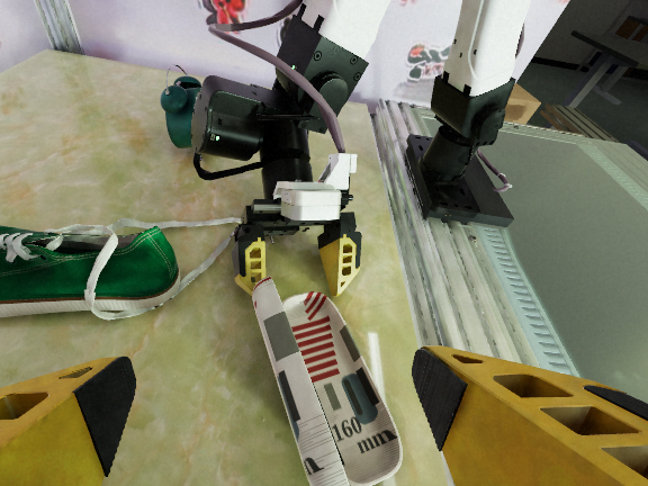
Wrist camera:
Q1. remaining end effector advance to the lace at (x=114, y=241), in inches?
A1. 6.7

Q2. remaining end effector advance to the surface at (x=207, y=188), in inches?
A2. 14.1

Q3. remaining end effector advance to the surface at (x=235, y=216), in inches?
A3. 12.3

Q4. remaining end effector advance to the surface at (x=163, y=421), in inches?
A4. 3.8

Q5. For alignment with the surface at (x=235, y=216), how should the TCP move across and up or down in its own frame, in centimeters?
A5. 5.0 to the left / 5.5 down

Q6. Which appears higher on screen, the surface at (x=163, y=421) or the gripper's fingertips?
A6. the gripper's fingertips

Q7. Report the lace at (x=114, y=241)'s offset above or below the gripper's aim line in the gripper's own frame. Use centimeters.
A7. 2.8 down

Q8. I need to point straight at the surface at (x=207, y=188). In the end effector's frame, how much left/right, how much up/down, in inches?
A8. 3.6 to the left / 1.1 down

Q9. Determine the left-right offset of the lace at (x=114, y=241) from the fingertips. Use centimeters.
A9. 13.3 to the left

